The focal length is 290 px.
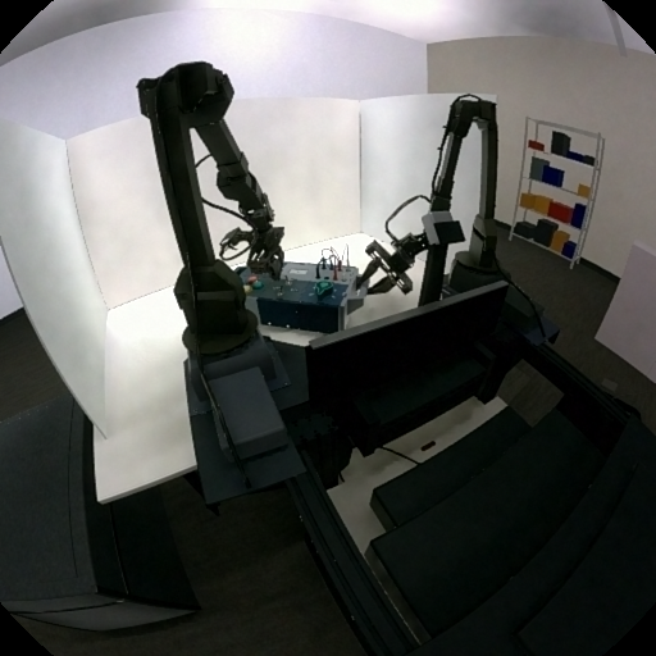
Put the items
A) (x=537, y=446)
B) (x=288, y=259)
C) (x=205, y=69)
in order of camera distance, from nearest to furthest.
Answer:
1. (x=205, y=69)
2. (x=537, y=446)
3. (x=288, y=259)

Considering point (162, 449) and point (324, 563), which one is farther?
point (162, 449)

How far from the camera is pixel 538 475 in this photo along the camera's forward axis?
0.329 meters

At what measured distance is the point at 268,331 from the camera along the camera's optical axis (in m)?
0.726

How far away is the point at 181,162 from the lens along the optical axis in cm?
26.7

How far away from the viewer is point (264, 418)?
0.336 m

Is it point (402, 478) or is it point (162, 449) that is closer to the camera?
point (402, 478)

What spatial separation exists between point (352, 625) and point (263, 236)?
1.020 meters

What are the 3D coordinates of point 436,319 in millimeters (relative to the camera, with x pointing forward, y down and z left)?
(420, -12, -162)

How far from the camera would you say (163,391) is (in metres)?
0.562

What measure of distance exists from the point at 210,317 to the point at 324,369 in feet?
0.590

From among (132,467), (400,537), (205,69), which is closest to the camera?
(205,69)

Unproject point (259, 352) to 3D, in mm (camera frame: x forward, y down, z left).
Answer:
(408, 35, 97)

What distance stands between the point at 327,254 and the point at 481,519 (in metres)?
0.997

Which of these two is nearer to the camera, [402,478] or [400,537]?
[400,537]

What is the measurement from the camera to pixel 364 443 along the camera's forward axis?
0.415 m

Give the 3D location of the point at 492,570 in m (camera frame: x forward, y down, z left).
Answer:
(0.235, 0.300, -0.203)

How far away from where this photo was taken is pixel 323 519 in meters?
0.273

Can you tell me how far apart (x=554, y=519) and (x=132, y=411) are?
0.780m

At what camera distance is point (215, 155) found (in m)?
0.394

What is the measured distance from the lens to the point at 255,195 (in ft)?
1.672

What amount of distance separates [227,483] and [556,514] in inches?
18.02

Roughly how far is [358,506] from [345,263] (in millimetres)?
808
